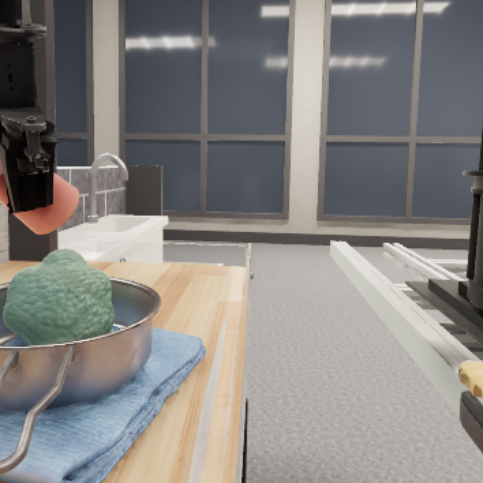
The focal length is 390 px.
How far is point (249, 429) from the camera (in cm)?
105.1
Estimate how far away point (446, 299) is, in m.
0.292
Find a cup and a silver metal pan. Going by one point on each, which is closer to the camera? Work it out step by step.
Cup: pixel (62, 191), depth ≈ 27.1 cm
Silver metal pan: pixel (6, 389), depth ≈ 14.7 cm
Comparison: 14.7 < 27.1
Closer: silver metal pan
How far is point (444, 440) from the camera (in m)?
1.022
